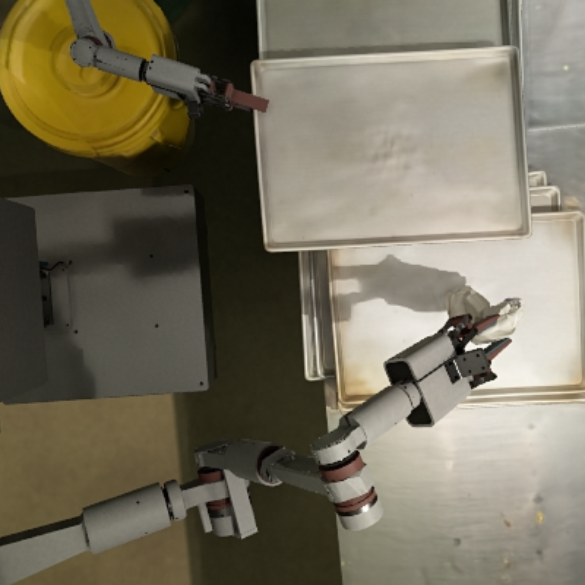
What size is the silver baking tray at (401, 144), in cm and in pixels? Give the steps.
Actual size ~ 46.6 cm
Edge pixels: (256, 156), (526, 141)
Apparent size = sqrt((526 - 256)**2 + (156 - 141)**2) = 270 px
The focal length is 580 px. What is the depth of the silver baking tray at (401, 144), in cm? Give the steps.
Distance = focal length * actual size / apparent size = 580 * 46.6 / 270 = 100.1 cm
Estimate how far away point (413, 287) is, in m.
1.039
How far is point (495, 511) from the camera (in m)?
1.092
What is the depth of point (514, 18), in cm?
106.9
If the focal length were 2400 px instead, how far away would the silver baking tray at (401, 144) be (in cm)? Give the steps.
Distance = focal length * actual size / apparent size = 2400 * 46.6 / 270 = 414.2 cm
